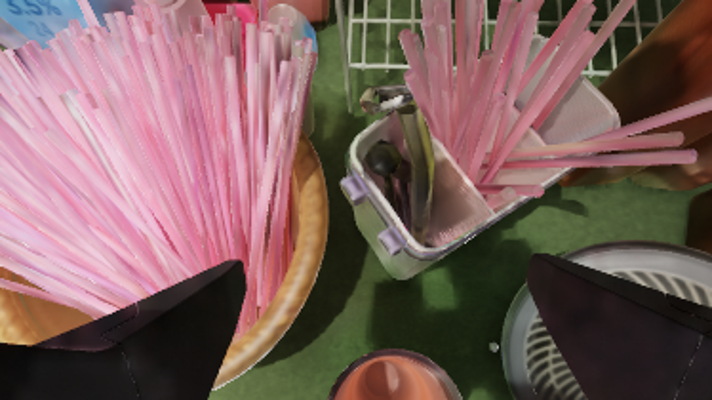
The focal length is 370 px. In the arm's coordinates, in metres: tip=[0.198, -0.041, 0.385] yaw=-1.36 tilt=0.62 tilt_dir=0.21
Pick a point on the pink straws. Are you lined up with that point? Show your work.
Pink straws: pixel (482, 105)
Spot straight below the gripper: (370, 303)
Gap right in the picture ≈ 0.075 m
Gap up in the picture ≈ 0.123 m
Picture right, in the arm's axes = (cos(yaw), sin(yaw)) = (cos(-1.36), sin(-1.36)) = (0.209, -0.978)
Picture up, in the arm's axes = (-sin(yaw), cos(yaw)) = (0.978, 0.209)
Move = gap right * picture right + gap up * picture up = 0.075 * (0.209, -0.978) + 0.123 * (0.978, 0.209) = (0.136, -0.048) m
New position = tip + move = (0.198, -0.041) + (0.136, -0.048) = (0.334, -0.089) m
Distance to move = sqrt(0.136^2 + (-0.048)^2) = 0.144 m
Lined up (within 0.02 m)? 0.144 >= 0.02, so no
